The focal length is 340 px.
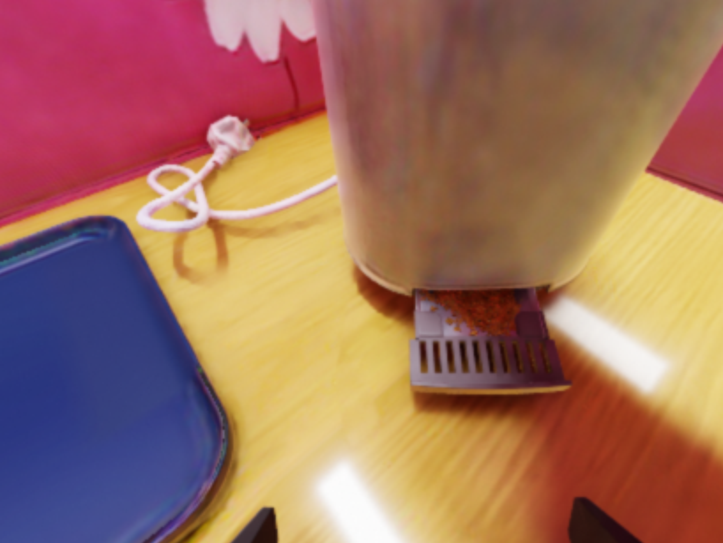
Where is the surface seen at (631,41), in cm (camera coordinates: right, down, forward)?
(6.4, -5.4, 7.2)

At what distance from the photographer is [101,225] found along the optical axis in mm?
252

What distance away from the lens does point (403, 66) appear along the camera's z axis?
8.6 centimetres

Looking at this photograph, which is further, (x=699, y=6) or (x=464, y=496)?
(x=464, y=496)

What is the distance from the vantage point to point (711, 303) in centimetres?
17.7

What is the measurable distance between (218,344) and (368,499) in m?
0.109

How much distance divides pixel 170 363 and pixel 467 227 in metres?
0.161

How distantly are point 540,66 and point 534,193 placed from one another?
0.042m

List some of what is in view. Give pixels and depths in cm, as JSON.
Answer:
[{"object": "crumb tray", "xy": [458, 382], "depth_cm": 14.0}, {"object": "crumbs", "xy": [497, 298], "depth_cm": 16.2}, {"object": "toaster power cord", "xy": [220, 214], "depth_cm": 23.9}]

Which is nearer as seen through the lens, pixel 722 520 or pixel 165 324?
pixel 722 520

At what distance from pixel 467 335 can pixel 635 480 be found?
89 millimetres

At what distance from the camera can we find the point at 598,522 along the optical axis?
0.243 ft

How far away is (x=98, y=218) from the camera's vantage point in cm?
25.1

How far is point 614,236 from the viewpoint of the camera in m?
0.219

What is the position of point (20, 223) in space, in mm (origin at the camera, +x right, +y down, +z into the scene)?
(-243, -34, 272)

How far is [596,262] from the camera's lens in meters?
0.205

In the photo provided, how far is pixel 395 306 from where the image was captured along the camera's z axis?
196 mm
